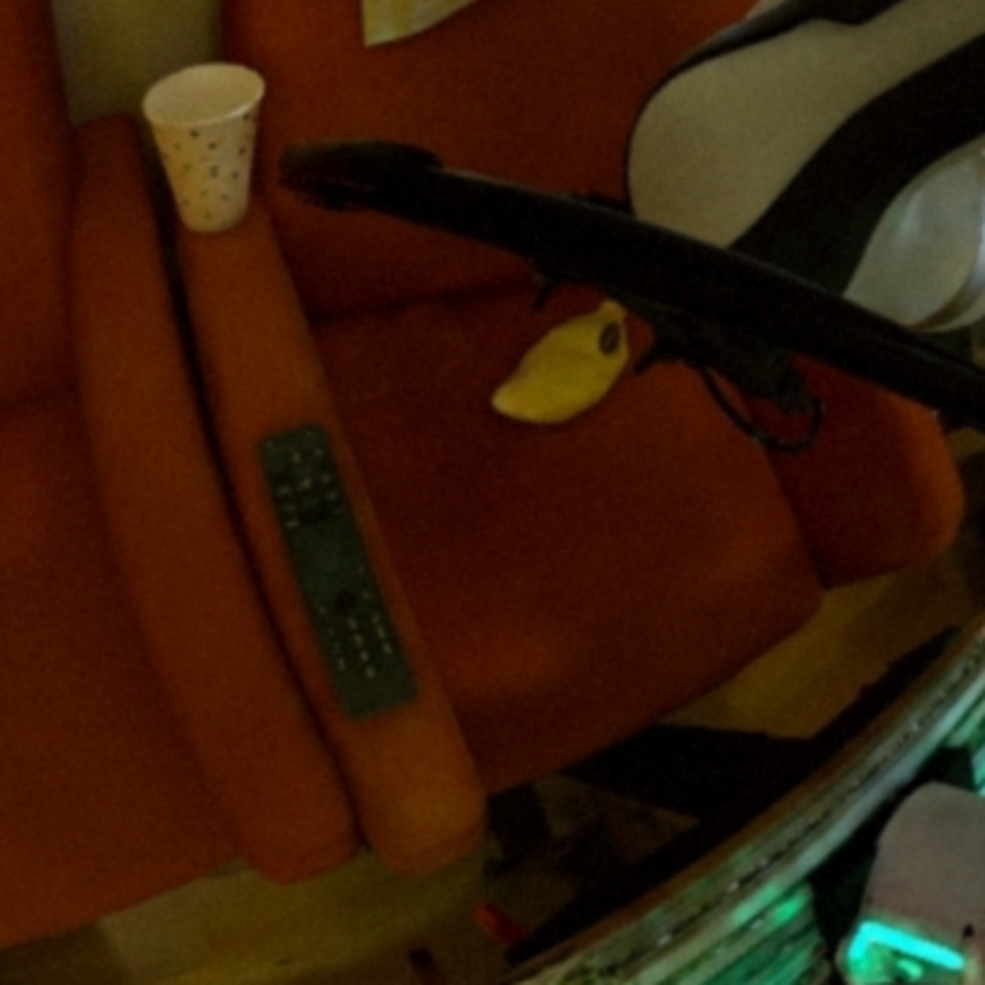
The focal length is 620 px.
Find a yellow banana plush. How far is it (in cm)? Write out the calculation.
Position in the image: (570, 357)
Opposite edges: (540, 340), (598, 398)
Size in pixels = sqrt((598 - 540)**2 + (398 - 340)**2) = 82 px
Physical size ~ 9.0 cm
Distance from the camera = focal length * physical size / size in pixels = 620 * 9.0 / 82 = 68.0 cm
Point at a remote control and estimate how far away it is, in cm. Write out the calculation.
Position in the image: (346, 597)
Opposite edges: (296, 584), (369, 558)
Size in pixels = sqrt((369 - 296)**2 + (584 - 558)**2) = 77 px
Physical size ~ 4.5 cm
Distance from the camera = focal length * physical size / size in pixels = 620 * 4.5 / 77 = 36.2 cm
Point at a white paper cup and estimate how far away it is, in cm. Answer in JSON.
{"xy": [213, 178], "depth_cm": 37.3}
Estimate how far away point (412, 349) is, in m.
0.65
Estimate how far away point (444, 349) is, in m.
0.66
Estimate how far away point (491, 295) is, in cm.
70.2
